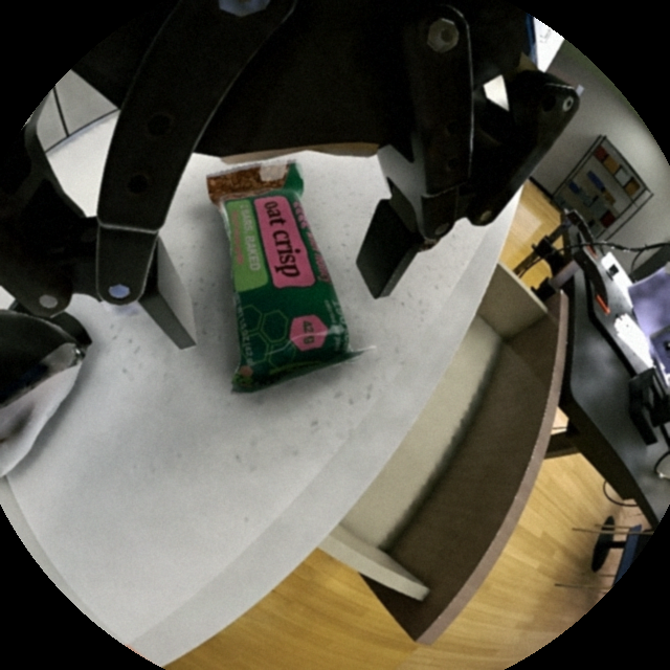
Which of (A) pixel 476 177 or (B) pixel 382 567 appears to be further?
(B) pixel 382 567

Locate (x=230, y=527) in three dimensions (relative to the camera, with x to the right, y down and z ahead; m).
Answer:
(-0.039, 0.072, 0.072)

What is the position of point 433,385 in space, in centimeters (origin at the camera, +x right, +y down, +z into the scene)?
(4.6, 2.4, 11.4)

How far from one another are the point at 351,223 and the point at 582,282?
39.9cm

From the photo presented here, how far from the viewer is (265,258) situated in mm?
98

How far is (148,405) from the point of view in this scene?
0.084 metres

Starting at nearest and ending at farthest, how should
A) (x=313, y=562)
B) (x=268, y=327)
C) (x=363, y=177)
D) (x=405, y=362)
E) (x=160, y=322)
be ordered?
(x=160, y=322) < (x=268, y=327) < (x=405, y=362) < (x=363, y=177) < (x=313, y=562)

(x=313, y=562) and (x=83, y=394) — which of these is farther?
(x=313, y=562)

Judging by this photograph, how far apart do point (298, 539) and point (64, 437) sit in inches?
4.55

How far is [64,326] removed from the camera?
0.080 metres

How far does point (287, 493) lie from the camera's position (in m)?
0.083

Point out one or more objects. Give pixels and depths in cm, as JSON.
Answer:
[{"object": "green snack pack", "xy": [273, 333], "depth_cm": 8.6}]

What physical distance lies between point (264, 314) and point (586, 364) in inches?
13.04

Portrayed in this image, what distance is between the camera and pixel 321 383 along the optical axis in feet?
0.341

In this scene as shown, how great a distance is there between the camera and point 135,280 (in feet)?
0.138

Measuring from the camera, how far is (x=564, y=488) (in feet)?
3.139

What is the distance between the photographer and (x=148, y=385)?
8.7 cm

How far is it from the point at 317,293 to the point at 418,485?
9.96 inches
